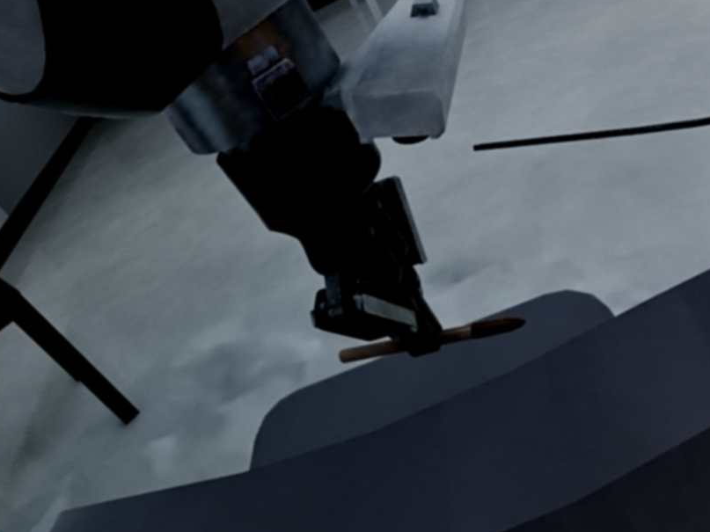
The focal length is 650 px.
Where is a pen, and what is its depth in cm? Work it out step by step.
Pixel: (492, 330)
Edges: (439, 338), (525, 320)
Apparent size = sqrt((525 - 439)**2 + (338 - 320)**2) = 88 px
Physical size ~ 5.6 cm
Distance = focal length * physical size / apparent size = 650 * 5.6 / 88 = 41.4 cm
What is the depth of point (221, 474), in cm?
142.6
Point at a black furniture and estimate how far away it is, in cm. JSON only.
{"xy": [0, 305], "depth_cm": 147.3}
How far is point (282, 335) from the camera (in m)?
1.753
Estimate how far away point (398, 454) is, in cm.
15.1
